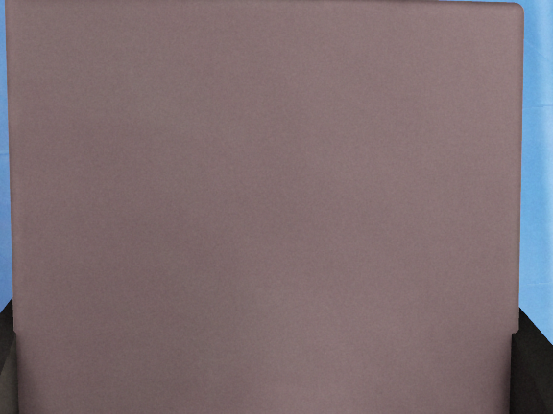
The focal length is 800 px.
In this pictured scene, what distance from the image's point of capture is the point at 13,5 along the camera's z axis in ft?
0.361

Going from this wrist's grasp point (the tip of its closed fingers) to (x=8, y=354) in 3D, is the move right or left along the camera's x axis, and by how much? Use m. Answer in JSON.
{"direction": "left", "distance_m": 0.035}

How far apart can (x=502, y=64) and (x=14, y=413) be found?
3.34 inches

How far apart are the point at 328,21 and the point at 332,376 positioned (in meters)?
0.051

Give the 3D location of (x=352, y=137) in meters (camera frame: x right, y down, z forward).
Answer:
(0.011, -0.010, 0.114)

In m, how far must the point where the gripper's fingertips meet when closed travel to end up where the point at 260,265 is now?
0.021

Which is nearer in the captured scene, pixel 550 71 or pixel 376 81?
pixel 376 81

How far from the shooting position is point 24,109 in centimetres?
11.1

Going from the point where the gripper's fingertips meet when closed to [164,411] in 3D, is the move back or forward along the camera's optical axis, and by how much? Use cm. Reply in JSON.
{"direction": "back", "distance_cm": 2.0}

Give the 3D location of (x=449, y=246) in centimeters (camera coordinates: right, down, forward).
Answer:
(2.5, 0.6, 11.5)

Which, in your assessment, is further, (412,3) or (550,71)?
(550,71)

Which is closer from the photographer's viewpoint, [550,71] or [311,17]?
[311,17]

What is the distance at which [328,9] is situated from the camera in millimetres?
112

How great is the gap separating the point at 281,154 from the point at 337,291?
21 millimetres

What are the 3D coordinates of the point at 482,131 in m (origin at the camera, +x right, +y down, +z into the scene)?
(0.029, -0.011, 0.114)

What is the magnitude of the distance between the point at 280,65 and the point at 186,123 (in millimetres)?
15

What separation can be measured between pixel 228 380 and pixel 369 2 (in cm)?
5.7

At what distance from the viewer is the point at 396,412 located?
11.7 centimetres

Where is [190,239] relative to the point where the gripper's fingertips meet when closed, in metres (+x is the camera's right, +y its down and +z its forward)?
(-0.010, -0.008, -0.022)

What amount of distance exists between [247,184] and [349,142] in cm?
1.6

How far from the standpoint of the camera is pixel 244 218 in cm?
11.4

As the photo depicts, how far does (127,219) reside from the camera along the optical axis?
11.3 centimetres

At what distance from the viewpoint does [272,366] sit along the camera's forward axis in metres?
0.116

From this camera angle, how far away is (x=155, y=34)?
0.111m

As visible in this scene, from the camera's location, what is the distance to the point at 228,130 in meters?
0.113
